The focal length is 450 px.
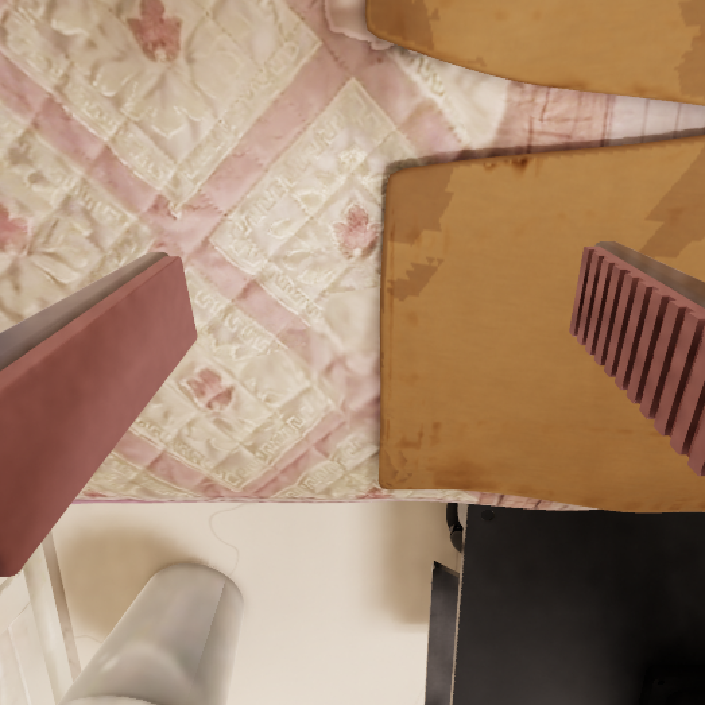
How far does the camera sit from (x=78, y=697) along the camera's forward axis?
65.4 centimetres

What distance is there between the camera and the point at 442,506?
0.815m

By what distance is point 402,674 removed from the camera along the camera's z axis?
37.70 inches

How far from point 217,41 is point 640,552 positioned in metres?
0.521

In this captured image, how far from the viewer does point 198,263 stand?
0.753 ft

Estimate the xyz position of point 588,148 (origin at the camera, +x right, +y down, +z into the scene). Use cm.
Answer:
(10.7, -9.3, 18.9)

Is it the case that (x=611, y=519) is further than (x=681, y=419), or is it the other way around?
(x=611, y=519)

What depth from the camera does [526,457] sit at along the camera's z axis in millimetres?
259

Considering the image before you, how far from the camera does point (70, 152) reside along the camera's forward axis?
0.212 metres

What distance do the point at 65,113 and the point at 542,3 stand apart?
21.9 centimetres

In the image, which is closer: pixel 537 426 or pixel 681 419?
pixel 681 419

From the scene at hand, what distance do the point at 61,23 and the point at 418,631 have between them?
1.030 metres

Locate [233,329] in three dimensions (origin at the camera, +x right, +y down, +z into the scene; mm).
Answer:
(-63, -14, 243)

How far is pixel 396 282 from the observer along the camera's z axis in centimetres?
22.3

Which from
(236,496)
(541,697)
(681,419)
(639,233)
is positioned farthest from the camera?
(541,697)

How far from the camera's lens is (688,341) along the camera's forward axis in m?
0.058

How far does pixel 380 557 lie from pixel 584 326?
0.859m

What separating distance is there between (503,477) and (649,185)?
0.574 feet

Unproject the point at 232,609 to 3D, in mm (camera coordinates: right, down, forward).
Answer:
(-208, 450, 849)

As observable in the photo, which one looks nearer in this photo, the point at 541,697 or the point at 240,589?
the point at 541,697

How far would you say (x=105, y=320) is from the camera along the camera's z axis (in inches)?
2.65

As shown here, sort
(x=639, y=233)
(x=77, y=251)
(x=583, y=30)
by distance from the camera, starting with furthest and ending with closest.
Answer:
(x=77, y=251) > (x=639, y=233) > (x=583, y=30)

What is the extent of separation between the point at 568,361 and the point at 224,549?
2.638 feet
